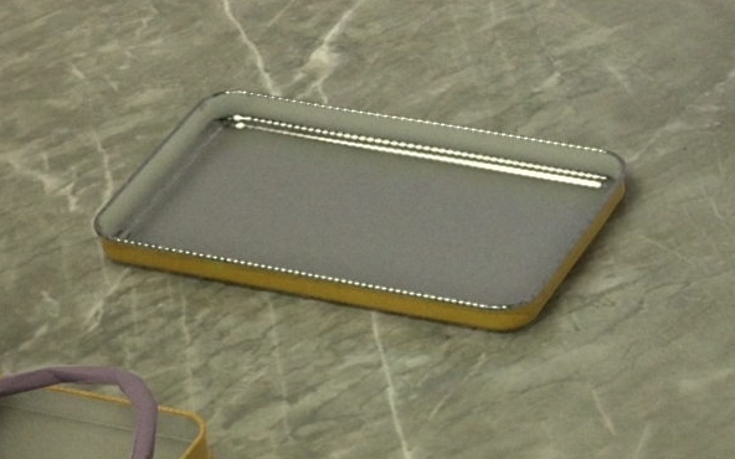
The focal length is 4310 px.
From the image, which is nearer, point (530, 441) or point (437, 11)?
point (530, 441)

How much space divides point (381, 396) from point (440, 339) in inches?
1.66

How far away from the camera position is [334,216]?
68.99 inches

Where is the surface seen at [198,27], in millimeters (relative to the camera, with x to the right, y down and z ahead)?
(-74, -89, 1893)

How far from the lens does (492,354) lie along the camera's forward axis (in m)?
1.659

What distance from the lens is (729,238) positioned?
171.2 cm

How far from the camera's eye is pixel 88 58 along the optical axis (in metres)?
1.879

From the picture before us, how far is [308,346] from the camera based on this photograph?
167.6 centimetres

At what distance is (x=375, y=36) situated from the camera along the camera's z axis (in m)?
1.872

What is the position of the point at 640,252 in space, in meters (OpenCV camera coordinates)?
(0.108, 0.009, 1.709)

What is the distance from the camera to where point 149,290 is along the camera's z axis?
1.720 metres

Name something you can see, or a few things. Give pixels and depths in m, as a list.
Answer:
- shallow rectangular tray (271, 195): 1.770 m

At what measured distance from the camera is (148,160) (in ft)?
5.824

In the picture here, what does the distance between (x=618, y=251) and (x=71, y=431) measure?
251 millimetres

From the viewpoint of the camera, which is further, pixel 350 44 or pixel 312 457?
pixel 350 44

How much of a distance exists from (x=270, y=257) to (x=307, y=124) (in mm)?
96

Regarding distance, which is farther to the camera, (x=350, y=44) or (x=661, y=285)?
(x=350, y=44)

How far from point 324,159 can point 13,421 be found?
0.800 ft
